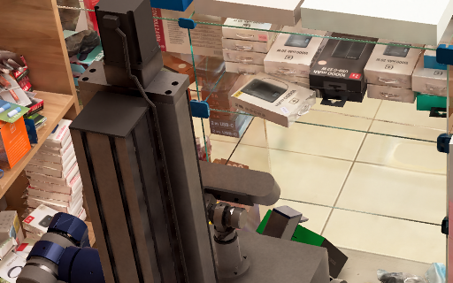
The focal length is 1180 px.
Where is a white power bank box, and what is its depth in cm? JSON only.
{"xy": [288, 104], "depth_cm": 227.3}
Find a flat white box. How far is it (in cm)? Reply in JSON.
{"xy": [32, 183], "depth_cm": 253.2}
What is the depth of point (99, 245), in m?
1.585
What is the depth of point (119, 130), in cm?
144.9
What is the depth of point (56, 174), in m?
2.483
